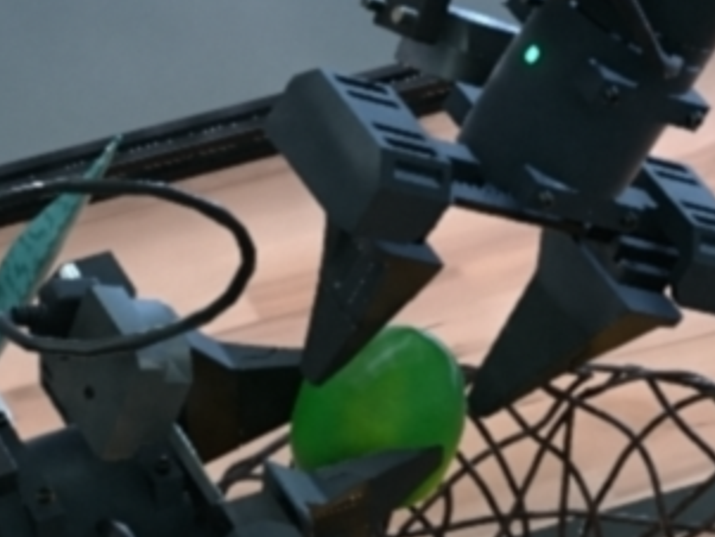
**How far does pixel x=172, y=455 lie from the point of view of this shot?**
116.8cm.

**Say the depth of pixel x=585, y=222.**
114.0cm.

**What's the as-the-crow-flies distance from pixel x=490, y=226 to pixel x=20, y=124?**
139.6cm.

**farther from camera: pixel x=20, y=124 than pixel x=490, y=226?**
Yes.

**I'm trying to figure out if pixel x=260, y=283 or pixel x=685, y=245 is closer to the camera. Which?**
Pixel x=685, y=245.

**Would you say pixel x=15, y=526 sits under 86cm away from the camera?**
No.

**Estimate, in the real 3D scene, the distance from pixel x=260, y=283 to pixel x=685, y=245.**
38.5cm.

